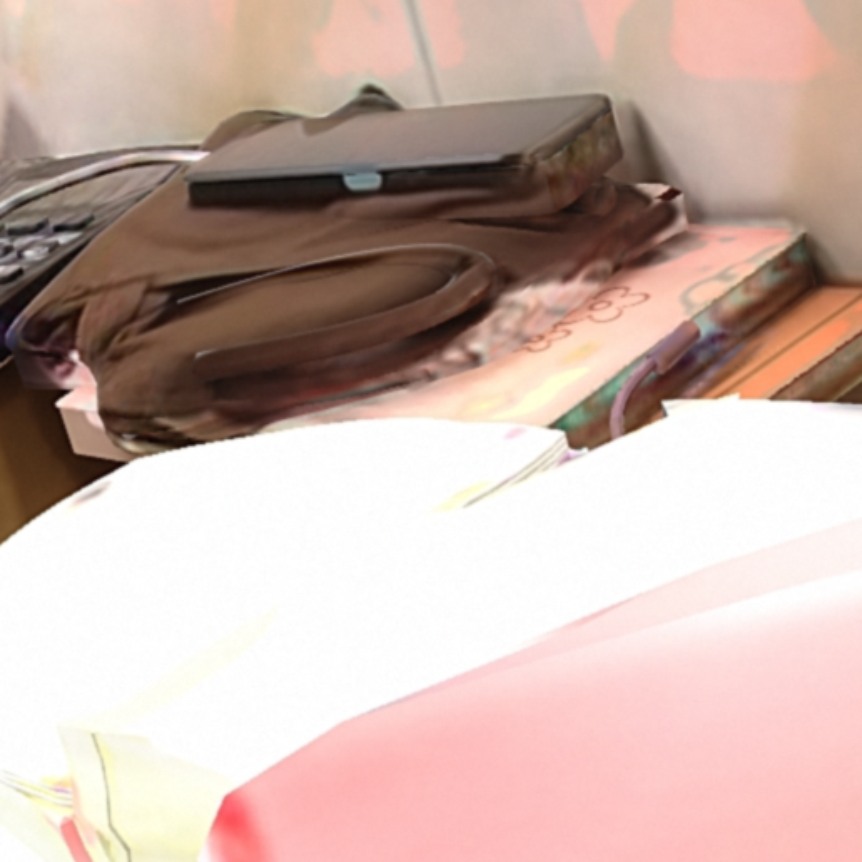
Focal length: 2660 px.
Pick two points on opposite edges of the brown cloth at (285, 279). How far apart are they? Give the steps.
Real span ≈ 24.0 cm
Opposite edges: (13, 355), (632, 183)
Span in pixels = √((632 − 13)² + (355 − 183)²) = 642 px
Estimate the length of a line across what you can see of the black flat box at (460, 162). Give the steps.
Real span ≈ 17.3 cm
Opposite edges: (187, 187), (624, 148)
Span in pixels = √((624 − 187)² + (187 − 148)²) = 439 px
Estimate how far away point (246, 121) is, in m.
1.12
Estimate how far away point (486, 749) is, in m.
0.24
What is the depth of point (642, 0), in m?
0.95
